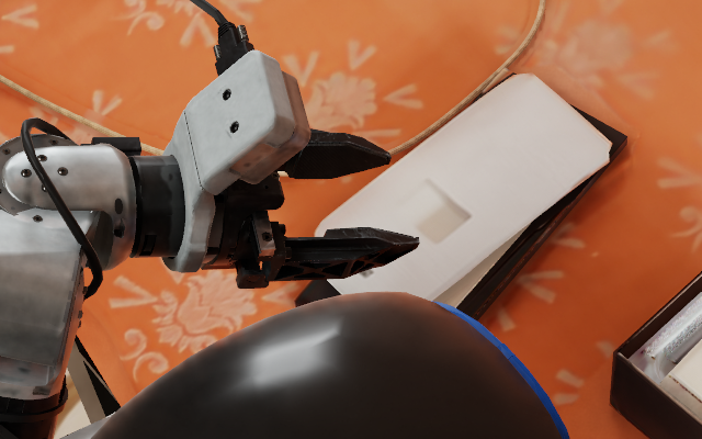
### Estimate the camera's range to the open phone box at x=641, y=392. Round it. Tell me briefly.
The camera sees the open phone box at x=641, y=392 at a depth of 0.99 meters.

### Give me the range from the camera to the thin beige cable at x=541, y=6. Round it. Tell me briefly.
The distance between the lens and the thin beige cable at x=541, y=6 is 1.20 meters.

### Compared with pixel x=343, y=364, is pixel x=344, y=233 farther from the camera?
Yes.

### So how far away from us is pixel x=340, y=152 in this picture? Round it. Tell me briefly.
From the viewpoint of this photo, pixel x=340, y=152 is 0.95 meters away.

### quick check: pixel x=430, y=310 or pixel x=246, y=35 closer to cam? Tell me briefly.
Of pixel x=430, y=310 and pixel x=246, y=35, the shallower in depth is pixel x=430, y=310.

